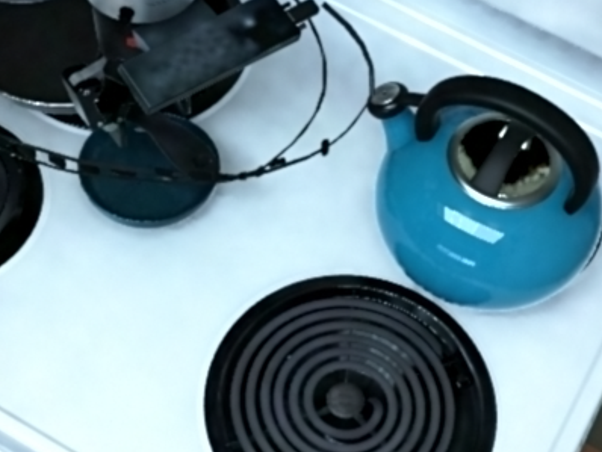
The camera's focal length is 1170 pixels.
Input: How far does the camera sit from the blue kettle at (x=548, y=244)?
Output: 95.2 cm
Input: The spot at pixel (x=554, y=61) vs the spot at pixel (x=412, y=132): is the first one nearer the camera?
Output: nope
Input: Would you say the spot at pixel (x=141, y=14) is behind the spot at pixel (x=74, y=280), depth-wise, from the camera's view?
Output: nope
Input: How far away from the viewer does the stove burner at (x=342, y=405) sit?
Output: 96.5 cm
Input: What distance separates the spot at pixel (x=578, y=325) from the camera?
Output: 103.1 cm
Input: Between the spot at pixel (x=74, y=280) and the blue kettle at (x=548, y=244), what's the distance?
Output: 40.6 cm
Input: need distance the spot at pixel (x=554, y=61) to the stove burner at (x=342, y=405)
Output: 42.9 cm
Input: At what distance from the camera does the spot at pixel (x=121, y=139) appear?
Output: 102.4 cm
